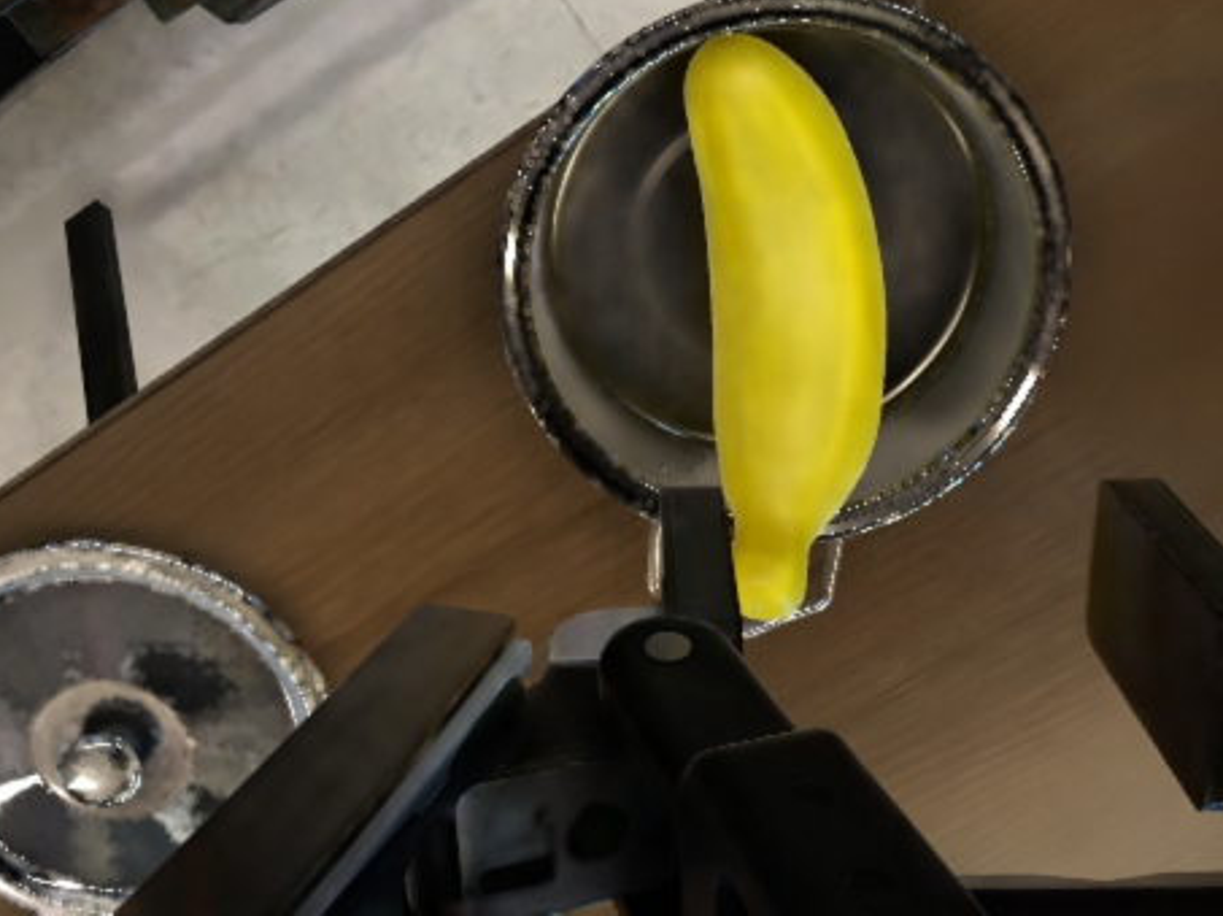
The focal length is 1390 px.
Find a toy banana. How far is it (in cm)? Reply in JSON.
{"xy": [786, 171], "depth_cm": 23.4}
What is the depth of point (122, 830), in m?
0.31
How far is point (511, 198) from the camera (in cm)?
23.4
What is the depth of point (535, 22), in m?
0.93
